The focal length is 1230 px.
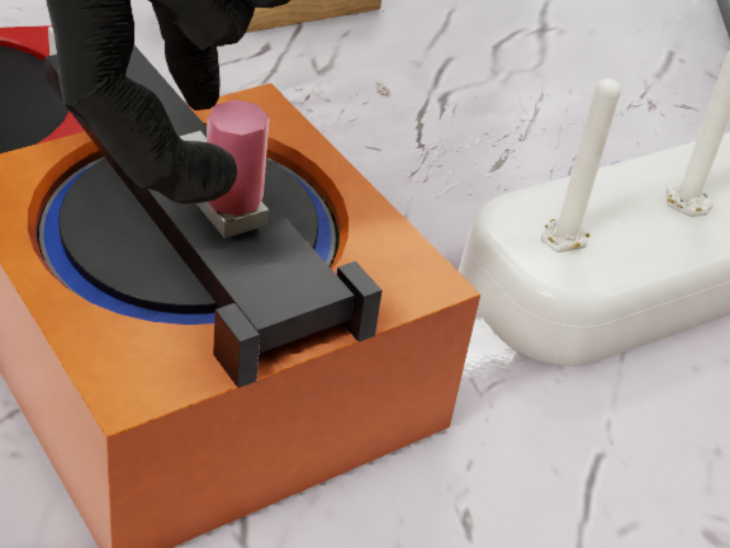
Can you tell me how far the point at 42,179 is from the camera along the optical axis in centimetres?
49.7

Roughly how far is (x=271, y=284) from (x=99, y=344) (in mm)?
65

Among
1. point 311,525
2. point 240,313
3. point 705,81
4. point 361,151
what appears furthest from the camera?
point 705,81

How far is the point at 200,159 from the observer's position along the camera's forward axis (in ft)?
1.283

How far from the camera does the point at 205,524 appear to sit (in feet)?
1.526

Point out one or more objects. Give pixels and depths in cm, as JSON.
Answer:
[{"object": "orange box", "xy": [112, 395], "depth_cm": 41.4}]

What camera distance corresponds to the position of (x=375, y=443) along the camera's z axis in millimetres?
498

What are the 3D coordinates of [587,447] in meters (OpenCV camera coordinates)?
(0.094, 0.074, 0.527)

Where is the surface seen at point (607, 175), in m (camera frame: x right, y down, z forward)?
(0.120, -0.048, 0.612)

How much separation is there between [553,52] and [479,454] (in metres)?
0.339

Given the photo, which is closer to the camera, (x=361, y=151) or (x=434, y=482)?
(x=434, y=482)

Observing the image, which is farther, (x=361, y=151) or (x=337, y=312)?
(x=361, y=151)

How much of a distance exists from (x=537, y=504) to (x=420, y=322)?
0.320 ft

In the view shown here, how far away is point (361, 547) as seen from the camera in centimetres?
47.4

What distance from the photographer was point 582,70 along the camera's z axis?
2.487ft

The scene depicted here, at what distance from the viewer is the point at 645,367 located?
22.34 inches

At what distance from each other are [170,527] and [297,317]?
9.7 centimetres

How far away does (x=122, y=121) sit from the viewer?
14.67 inches
